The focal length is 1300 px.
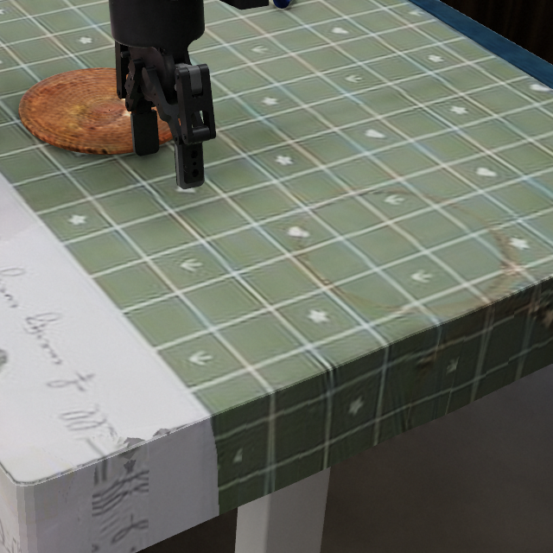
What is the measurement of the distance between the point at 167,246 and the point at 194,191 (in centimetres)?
8.4

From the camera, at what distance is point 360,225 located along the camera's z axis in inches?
41.85

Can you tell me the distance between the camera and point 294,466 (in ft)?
3.12

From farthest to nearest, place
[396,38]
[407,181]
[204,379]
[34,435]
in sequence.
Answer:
[396,38]
[407,181]
[204,379]
[34,435]

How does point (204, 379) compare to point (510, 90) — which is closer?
point (204, 379)

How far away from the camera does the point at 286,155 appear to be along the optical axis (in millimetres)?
1145

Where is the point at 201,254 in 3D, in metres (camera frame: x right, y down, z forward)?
(-0.058, -0.017, 1.016)

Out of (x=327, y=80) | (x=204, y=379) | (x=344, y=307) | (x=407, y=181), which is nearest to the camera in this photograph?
(x=204, y=379)

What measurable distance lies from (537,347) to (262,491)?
0.27 meters

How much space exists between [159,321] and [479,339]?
0.25 metres

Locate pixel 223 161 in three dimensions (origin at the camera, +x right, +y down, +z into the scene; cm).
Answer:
(-4.6, -10.0, 113.1)

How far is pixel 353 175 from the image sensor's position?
112.5 cm

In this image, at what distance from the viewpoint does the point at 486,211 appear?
1093 millimetres

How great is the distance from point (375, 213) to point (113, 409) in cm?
31.9

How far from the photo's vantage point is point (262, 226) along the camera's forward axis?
105.3 centimetres

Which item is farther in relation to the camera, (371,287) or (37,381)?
(371,287)

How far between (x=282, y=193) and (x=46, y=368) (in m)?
0.29

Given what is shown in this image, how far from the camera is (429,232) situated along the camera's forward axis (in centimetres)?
106.1

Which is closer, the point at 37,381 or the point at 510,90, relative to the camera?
the point at 37,381

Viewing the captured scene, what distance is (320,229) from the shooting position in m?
1.05

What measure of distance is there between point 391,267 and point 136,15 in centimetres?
27.8

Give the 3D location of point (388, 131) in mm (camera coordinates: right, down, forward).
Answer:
(102, -133, 1191)

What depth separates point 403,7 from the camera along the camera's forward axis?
1.41 meters
